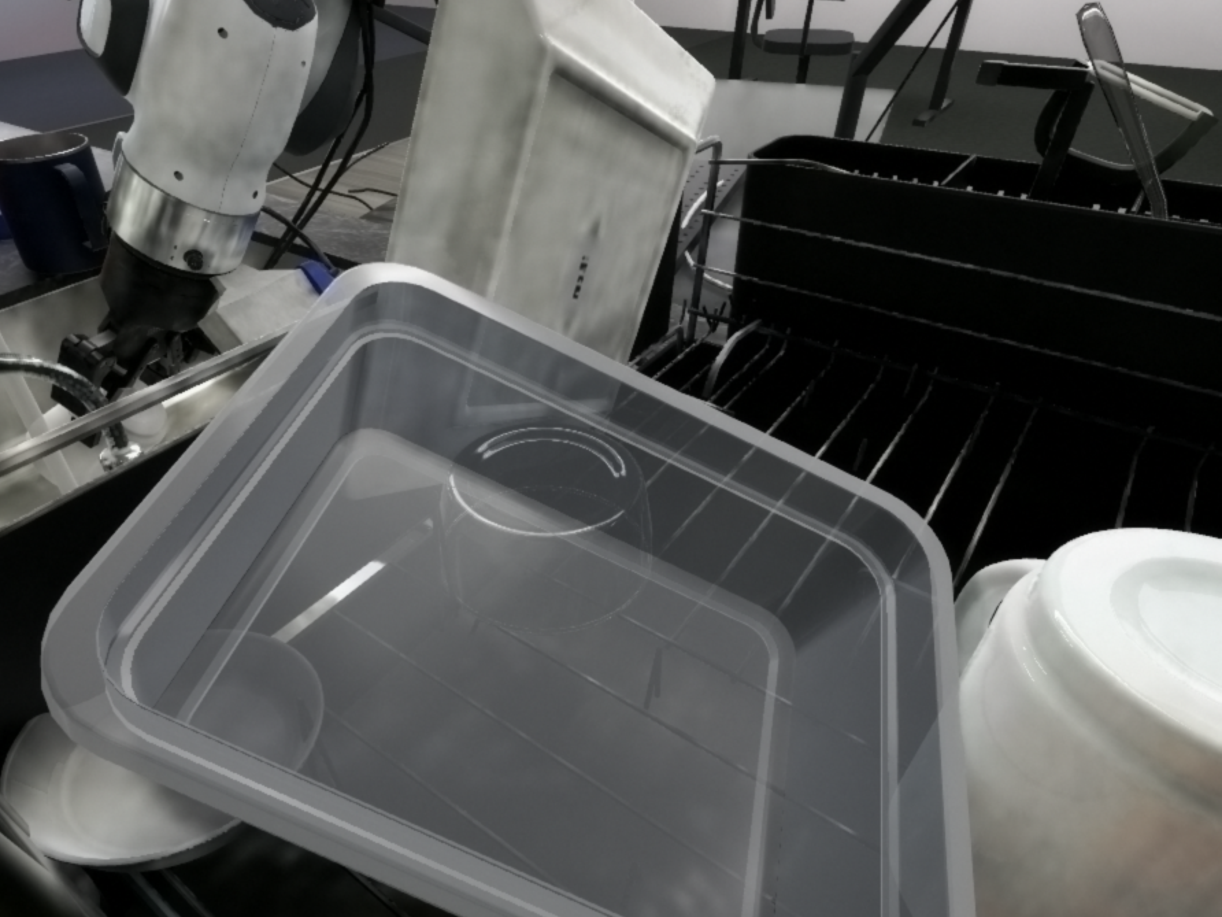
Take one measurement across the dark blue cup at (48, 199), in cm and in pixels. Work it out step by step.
Actual span ≈ 13.2 cm
Edge pixels: (27, 134), (73, 272)
Span in the image = √((73 − 27)² + (272 − 134)²) = 145 px
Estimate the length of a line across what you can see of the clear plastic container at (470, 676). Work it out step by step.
Actual span ≈ 17.5 cm
Edge pixels: (167, 471), (969, 826)
Span in the image = √((969 − 167)² + (826 − 471)²) = 877 px
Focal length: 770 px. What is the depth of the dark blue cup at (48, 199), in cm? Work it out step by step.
Distance = focal length × actual span / span in the image = 770 × 13.2 / 145 = 70.1 cm
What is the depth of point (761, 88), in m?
1.624
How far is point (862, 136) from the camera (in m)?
1.308
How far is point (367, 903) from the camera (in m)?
0.249
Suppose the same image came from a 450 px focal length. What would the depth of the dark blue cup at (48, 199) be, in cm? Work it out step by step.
Distance = focal length × actual span / span in the image = 450 × 13.2 / 145 = 41.0 cm
